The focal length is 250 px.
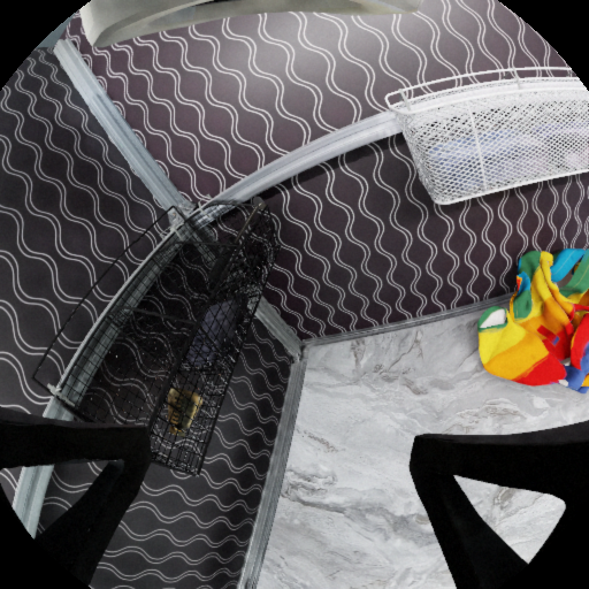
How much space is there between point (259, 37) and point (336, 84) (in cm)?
13.5

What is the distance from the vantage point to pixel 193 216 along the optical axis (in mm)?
380

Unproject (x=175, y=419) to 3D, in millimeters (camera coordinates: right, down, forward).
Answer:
(-113, 118, 194)

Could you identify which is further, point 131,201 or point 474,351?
point 474,351

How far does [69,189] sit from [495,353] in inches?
27.61

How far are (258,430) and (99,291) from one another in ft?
1.299

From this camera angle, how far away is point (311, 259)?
1.536 ft

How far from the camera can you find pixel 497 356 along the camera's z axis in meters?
0.297

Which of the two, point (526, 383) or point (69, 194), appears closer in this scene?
point (69, 194)

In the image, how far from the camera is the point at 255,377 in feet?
1.648

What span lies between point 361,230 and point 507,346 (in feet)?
1.059

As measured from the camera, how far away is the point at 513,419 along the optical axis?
0.239 meters

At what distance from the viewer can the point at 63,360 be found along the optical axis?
0.633ft

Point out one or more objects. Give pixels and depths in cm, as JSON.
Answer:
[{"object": "black wire basket", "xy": [155, 411], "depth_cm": 13.7}, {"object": "white mesh basket", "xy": [479, 144], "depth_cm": 15.4}]

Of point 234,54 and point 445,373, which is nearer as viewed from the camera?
point 234,54

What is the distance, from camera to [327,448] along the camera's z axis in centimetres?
38.5

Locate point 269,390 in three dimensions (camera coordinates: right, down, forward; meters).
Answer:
(-0.056, 0.218, 0.530)

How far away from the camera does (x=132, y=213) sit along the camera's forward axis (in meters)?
0.331
